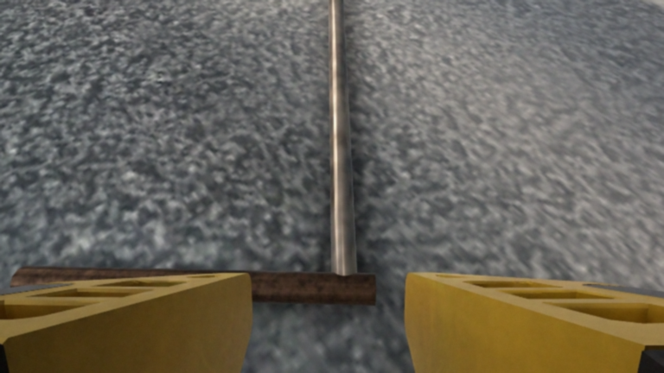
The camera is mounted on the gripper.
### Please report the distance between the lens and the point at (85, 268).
Its depth is about 124 mm.

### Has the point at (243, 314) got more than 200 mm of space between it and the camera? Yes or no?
No.

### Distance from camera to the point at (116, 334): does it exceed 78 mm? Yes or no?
No.

